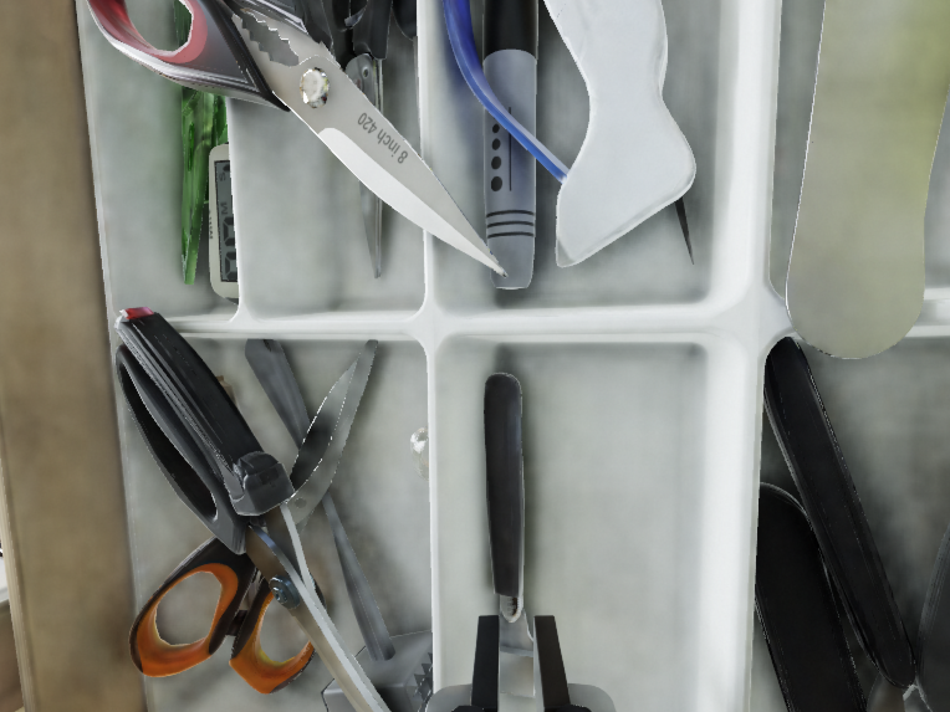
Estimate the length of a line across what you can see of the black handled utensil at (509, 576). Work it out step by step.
Actual size ≈ 14.9 cm
Endpoints: (500, 372), (515, 695)
Size in the image = √((515 − 500)² + (695 − 372)²) = 323 px
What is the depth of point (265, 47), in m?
0.176
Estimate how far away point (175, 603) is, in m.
0.235
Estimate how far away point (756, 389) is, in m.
0.108
